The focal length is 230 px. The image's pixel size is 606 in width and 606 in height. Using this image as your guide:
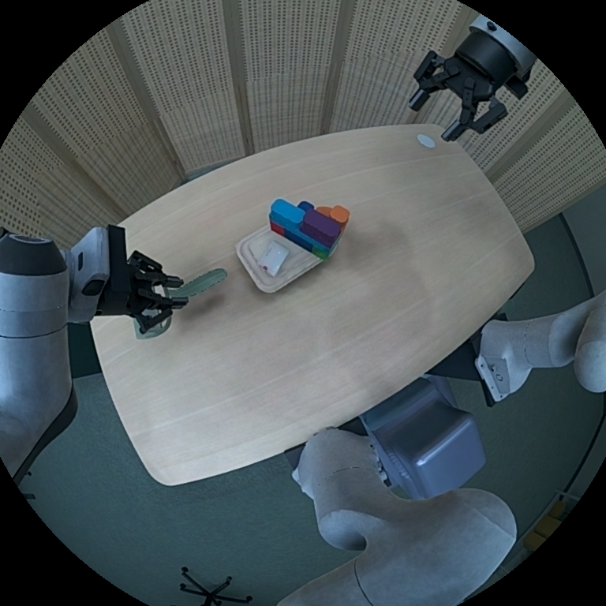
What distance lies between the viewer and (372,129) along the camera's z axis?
1.967 ft

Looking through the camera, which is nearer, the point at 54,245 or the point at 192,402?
the point at 54,245

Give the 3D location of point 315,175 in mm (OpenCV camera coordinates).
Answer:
(32, -329, 542)

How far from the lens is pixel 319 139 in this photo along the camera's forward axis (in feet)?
1.88

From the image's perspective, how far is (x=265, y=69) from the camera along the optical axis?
748 mm

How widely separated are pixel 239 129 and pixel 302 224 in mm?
1262

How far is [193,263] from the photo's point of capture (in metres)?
0.48

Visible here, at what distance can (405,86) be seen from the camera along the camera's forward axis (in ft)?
2.19

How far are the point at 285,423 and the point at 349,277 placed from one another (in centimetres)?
33.3

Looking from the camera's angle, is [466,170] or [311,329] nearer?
[311,329]

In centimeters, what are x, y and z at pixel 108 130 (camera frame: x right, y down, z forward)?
(-86.5, -76.6, 57.4)

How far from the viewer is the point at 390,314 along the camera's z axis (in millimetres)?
483

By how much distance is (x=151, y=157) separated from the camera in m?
0.93

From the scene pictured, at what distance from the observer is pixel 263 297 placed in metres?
0.48

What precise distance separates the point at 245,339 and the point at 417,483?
56.5 cm

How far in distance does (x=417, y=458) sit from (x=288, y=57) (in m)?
1.61

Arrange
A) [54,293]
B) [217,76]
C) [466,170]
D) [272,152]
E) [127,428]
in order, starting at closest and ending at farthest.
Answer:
1. [54,293]
2. [127,428]
3. [272,152]
4. [466,170]
5. [217,76]

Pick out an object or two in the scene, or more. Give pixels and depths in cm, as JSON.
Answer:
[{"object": "colourful toy block tower", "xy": [304, 233], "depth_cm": 38.3}, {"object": "green lint roller", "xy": [187, 290], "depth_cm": 38.8}]
